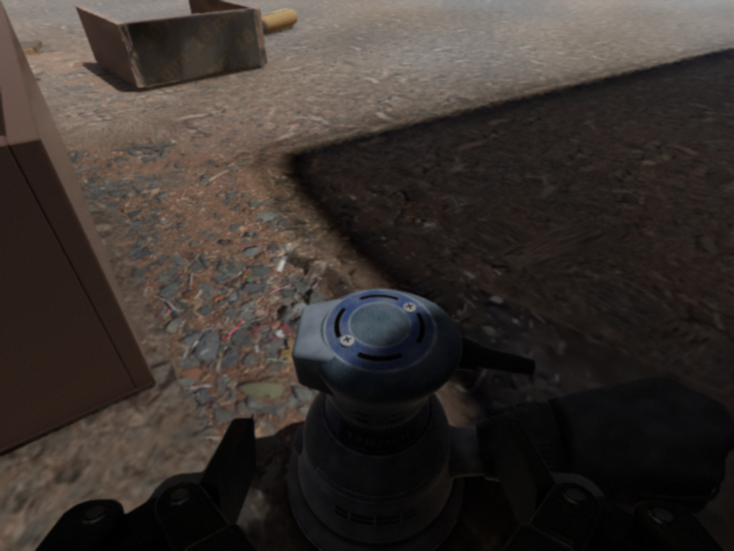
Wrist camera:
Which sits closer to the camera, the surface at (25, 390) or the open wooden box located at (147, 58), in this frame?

The nearer one is the surface at (25, 390).

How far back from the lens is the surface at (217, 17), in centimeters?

About 100.1 cm from the camera.

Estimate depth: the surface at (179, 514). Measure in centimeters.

Roughly 10.2 cm.

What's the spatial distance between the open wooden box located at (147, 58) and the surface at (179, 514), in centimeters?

I'd say 109.6 cm.

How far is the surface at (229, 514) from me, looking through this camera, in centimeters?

Close to 12.5 cm.

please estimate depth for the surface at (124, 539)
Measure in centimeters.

It's 10.2 cm away.

